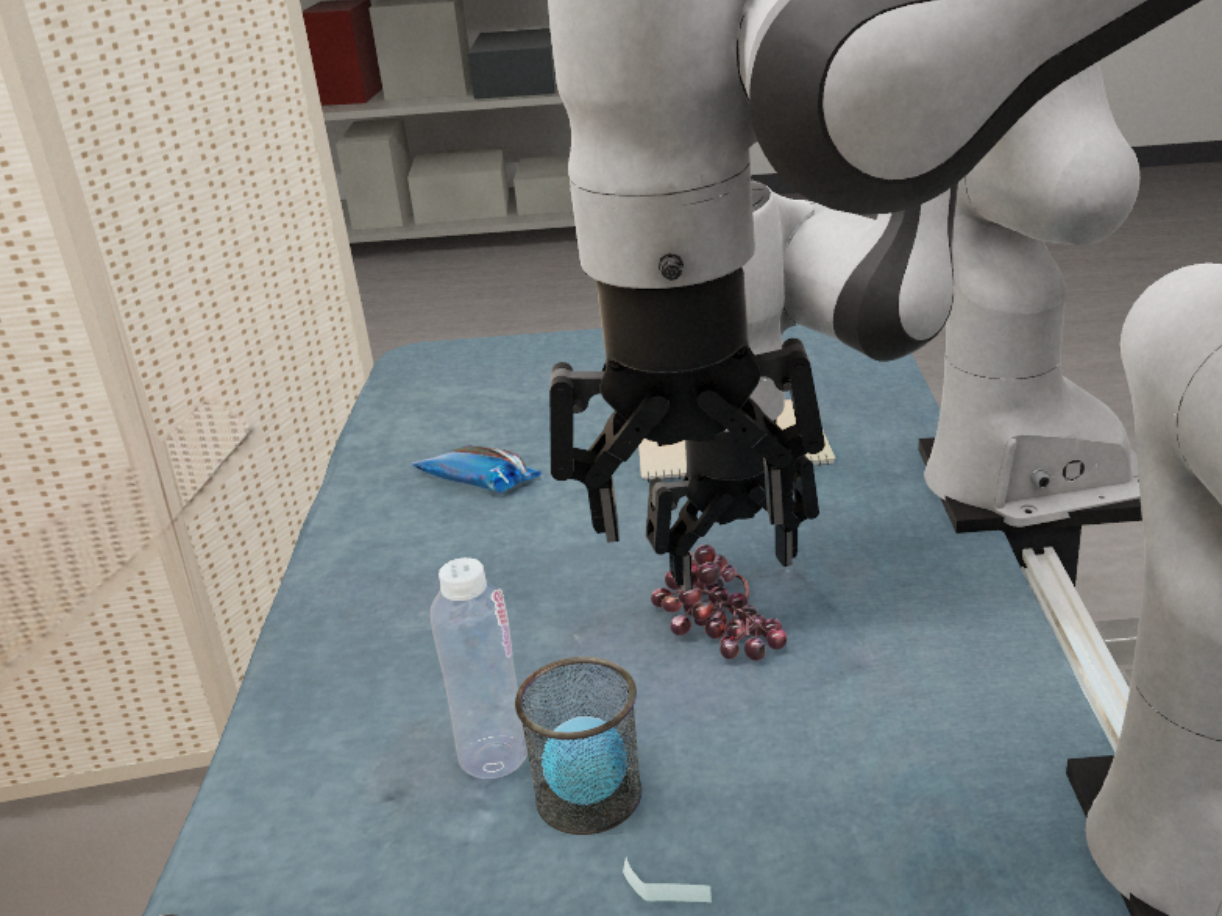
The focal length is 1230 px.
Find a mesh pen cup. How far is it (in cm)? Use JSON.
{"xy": [573, 815], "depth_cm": 89.8}
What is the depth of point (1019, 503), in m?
1.208
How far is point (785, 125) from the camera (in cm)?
47.4
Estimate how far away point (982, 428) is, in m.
1.190
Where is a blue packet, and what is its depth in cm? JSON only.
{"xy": [492, 475], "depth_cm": 132.4}
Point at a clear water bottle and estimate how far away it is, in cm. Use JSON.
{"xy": [476, 732], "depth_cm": 91.4}
